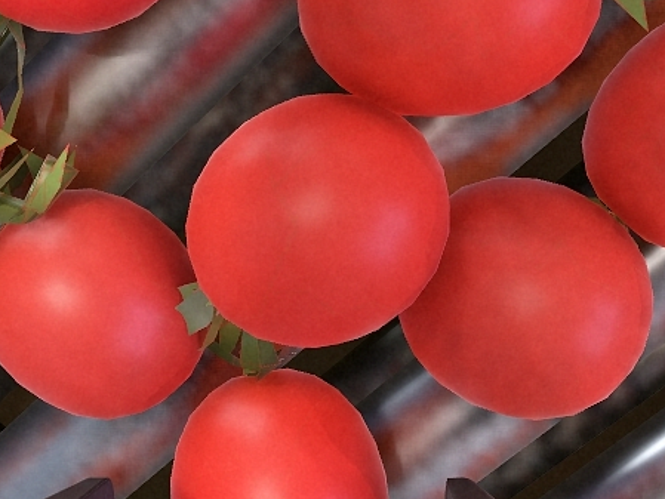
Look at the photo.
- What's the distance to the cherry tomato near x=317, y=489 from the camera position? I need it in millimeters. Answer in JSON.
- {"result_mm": 105}
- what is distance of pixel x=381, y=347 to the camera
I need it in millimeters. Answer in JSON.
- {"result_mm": 196}
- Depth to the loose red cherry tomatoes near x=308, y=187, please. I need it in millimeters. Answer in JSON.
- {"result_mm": 87}
